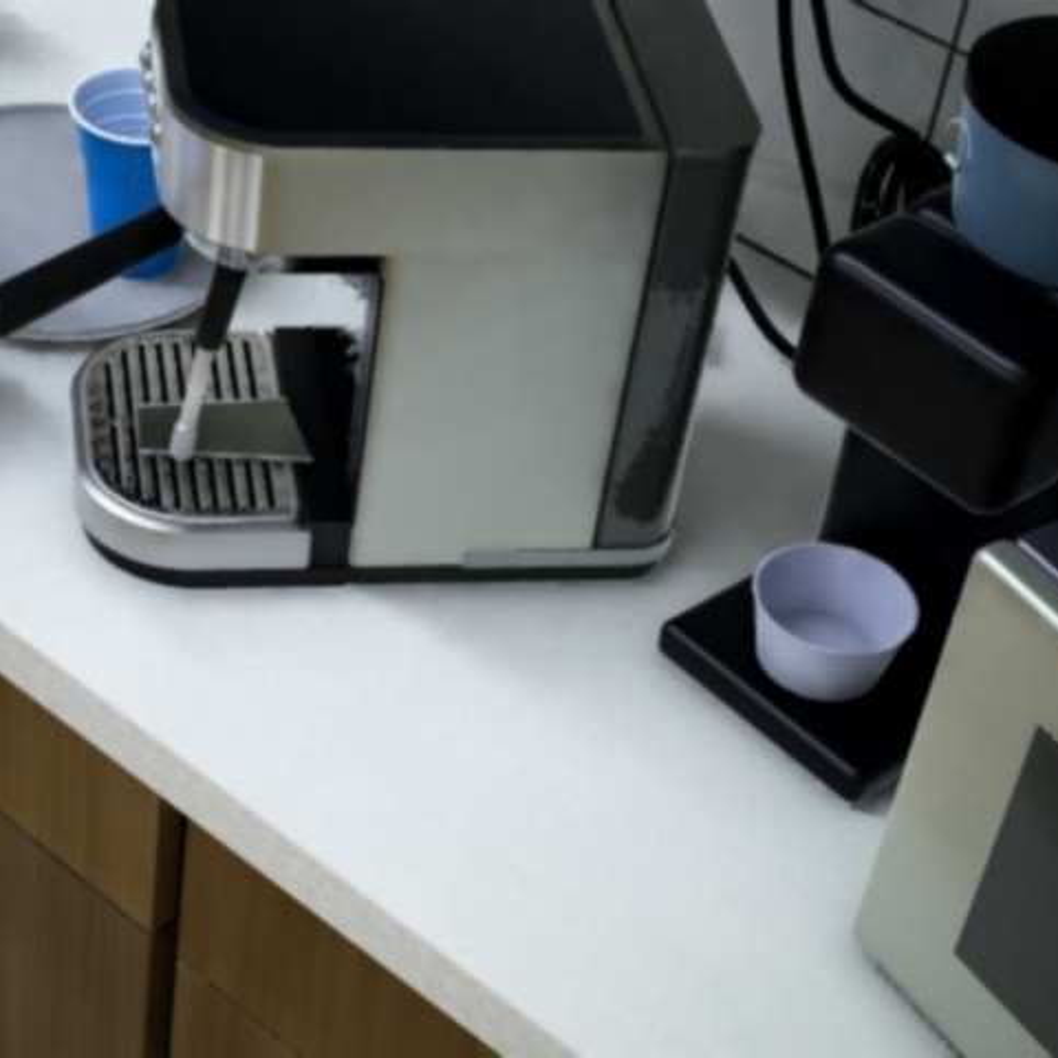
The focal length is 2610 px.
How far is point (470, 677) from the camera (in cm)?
142.8
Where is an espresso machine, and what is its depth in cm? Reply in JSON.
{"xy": [541, 206], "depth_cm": 131.9}
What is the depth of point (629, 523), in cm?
147.1
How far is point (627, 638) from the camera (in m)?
1.47
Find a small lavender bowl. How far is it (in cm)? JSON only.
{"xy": [816, 589], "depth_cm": 144.0}
